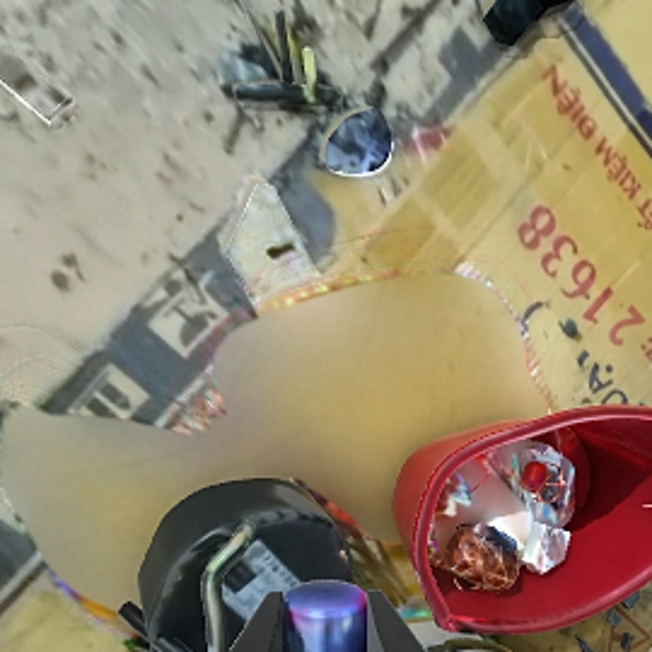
Which lies at the greater depth: the spot at (638,262) or the spot at (392,344)? Reply in plain English.
Answer: I'd go with the spot at (638,262).
Which lies at the greater depth: the red oval basket @ (641,460) or the spot at (35,650)? Reply in plain English.
Answer: I'd go with the red oval basket @ (641,460).
need distance the spot at (233,8) to the red oval basket @ (641,460)
Reply in plain English.
Answer: The distance is about 15.7 inches.
